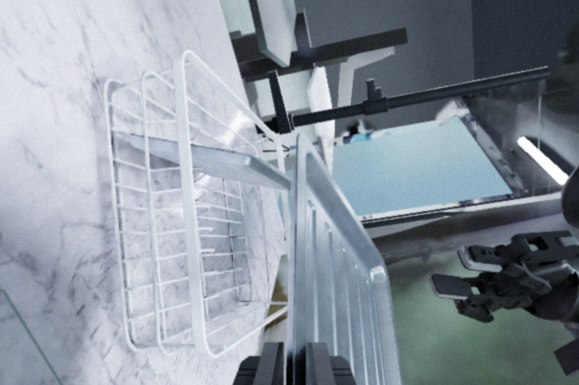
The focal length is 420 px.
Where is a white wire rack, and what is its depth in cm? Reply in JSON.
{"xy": [195, 265], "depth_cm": 37.0}
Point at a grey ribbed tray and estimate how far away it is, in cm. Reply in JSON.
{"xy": [229, 160], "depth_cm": 40.0}
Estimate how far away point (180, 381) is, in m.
0.499
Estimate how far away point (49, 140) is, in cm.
35.4
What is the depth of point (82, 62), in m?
0.414
